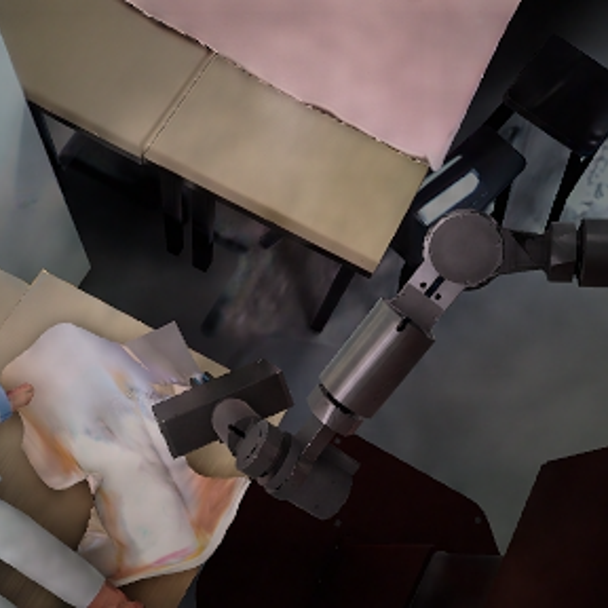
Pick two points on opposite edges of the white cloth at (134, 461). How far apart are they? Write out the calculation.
Actual size ≈ 35.5 cm
Endpoints: (74, 325), (182, 569)
Size in the image = √((182 - 74)² + (569 - 325)²) = 267 px
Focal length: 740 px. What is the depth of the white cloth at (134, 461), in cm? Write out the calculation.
Distance from the camera = focal length · actual size / size in the image = 740 · 35.5 / 267 = 98.4 cm
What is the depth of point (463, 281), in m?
0.621
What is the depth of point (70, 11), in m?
1.208
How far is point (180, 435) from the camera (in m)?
0.788
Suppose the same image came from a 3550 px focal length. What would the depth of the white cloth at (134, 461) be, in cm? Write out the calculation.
Distance from the camera = focal length · actual size / size in the image = 3550 · 35.5 / 267 = 472.0 cm
